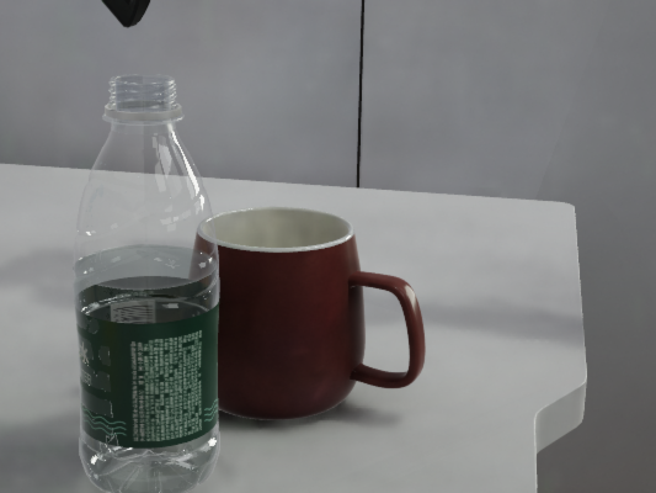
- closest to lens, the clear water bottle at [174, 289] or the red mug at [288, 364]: The clear water bottle
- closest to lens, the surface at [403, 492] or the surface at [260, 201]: The surface at [403, 492]
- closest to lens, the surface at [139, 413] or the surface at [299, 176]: The surface at [139, 413]
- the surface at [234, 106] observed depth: 1063 millimeters
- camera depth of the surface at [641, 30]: 1019 millimeters
